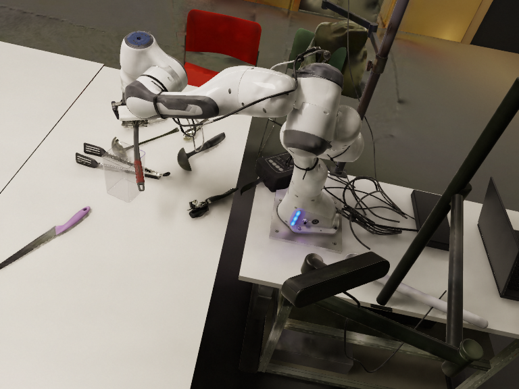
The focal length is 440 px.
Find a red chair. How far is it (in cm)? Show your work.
Position in the image: (217, 28)
Edge pixels: (184, 46), (258, 56)
Size in pixels = √((258 − 184)² + (56 − 46)²) = 75 px
Physical size ≈ 48.1 cm
Distance = focal length × physical size ÷ size in pixels = 440 × 48.1 ÷ 75 = 282.2 cm
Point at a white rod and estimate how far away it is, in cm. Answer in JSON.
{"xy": [432, 300], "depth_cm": 135.7}
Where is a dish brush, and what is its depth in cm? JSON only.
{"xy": [140, 175], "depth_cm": 132.4}
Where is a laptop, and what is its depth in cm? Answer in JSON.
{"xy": [499, 240], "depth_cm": 146.5}
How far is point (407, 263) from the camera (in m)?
1.205
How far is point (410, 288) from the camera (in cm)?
138.1
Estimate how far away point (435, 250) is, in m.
1.575
